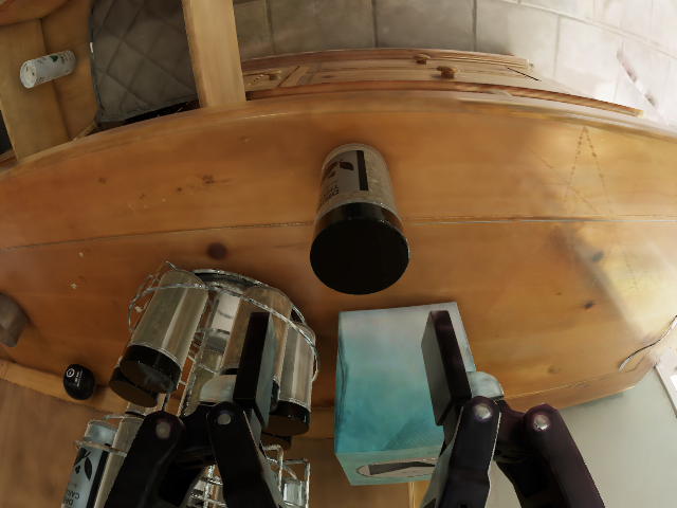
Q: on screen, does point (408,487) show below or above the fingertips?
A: Below.
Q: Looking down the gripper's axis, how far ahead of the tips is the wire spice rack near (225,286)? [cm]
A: 10.6 centimetres.
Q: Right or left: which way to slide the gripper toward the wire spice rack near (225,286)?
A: Left.
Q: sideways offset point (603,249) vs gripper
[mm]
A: Right by 246 millimetres.
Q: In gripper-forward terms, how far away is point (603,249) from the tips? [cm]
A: 11.6 centimetres.
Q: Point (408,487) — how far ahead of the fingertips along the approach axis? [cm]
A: 0.9 centimetres.
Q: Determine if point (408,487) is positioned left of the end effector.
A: No.
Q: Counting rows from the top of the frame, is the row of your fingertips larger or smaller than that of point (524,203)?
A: Larger.
